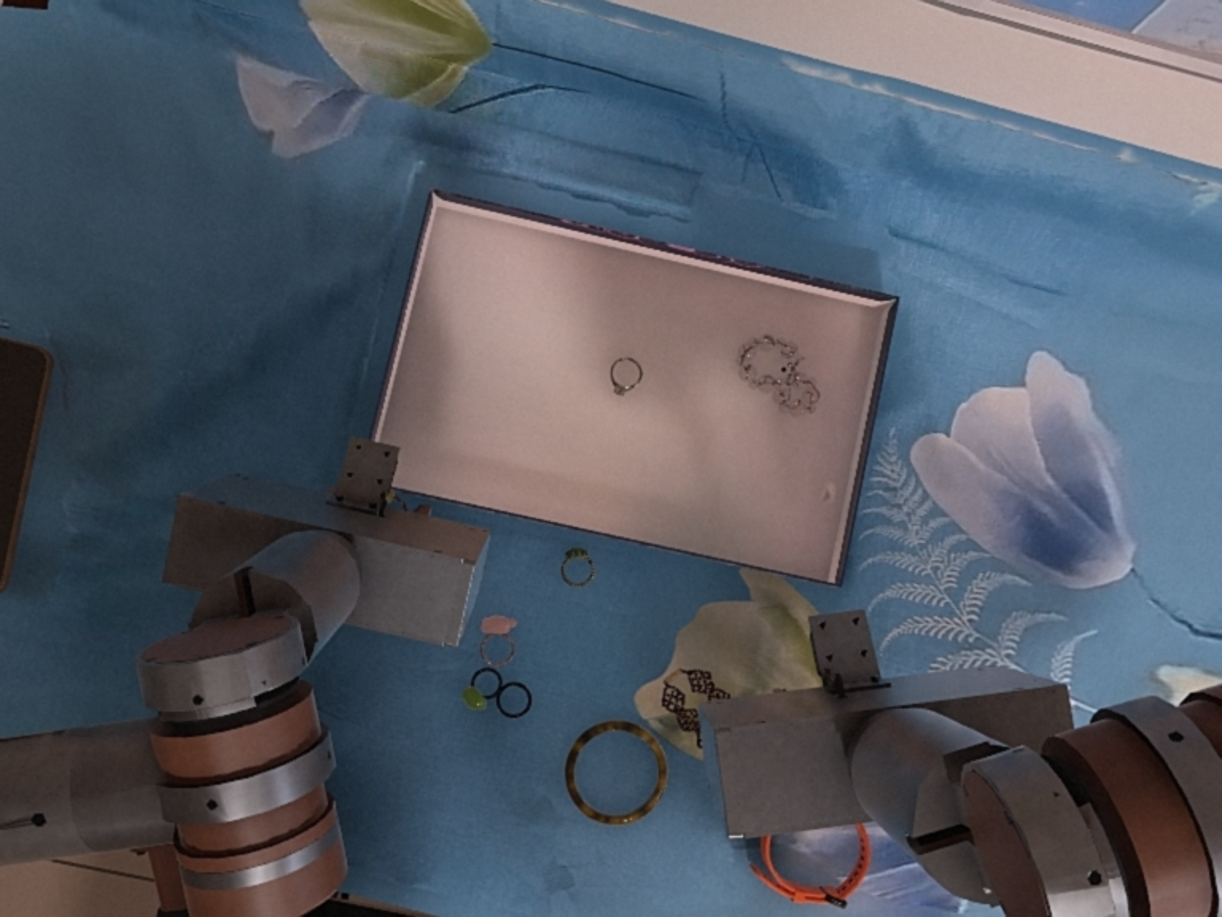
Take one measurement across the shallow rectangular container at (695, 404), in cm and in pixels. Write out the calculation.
Actual span: about 31.6 cm
Edge pixels: (394, 335), (870, 445)
Span in pixels = sqrt((870 - 394)^2 + (445 - 335)^2) = 489 px
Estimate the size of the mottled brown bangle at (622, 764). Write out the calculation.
Actual span: about 6.4 cm
Edge pixels: (579, 809), (652, 735)
Span in pixels = sqrt((652 - 579)^2 + (809 - 735)^2) = 104 px
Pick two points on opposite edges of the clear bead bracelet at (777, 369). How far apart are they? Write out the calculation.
Actual span: about 6.0 cm
Edge pixels: (744, 343), (817, 401)
Span in pixels = sqrt((817 - 744)^2 + (401 - 343)^2) = 93 px
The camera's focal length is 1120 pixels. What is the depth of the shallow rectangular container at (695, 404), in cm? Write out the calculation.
Depth = focal length * actual span / span in pixels = 1120 * 31.6 / 489 = 72.4 cm
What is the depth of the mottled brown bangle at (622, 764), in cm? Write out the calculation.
Depth = focal length * actual span / span in pixels = 1120 * 6.4 / 104 = 68.9 cm
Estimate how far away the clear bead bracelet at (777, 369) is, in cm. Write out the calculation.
Depth = focal length * actual span / span in pixels = 1120 * 6.0 / 93 = 72.3 cm
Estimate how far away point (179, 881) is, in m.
0.403
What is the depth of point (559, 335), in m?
0.725
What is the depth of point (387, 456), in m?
0.607
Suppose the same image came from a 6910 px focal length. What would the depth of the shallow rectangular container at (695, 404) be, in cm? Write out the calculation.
Depth = focal length * actual span / span in pixels = 6910 * 31.6 / 489 = 446.5 cm
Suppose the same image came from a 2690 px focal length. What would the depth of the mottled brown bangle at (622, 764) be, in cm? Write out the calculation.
Depth = focal length * actual span / span in pixels = 2690 * 6.4 / 104 = 165.5 cm
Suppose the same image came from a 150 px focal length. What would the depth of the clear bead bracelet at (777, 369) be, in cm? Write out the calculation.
Depth = focal length * actual span / span in pixels = 150 * 6.0 / 93 = 9.7 cm
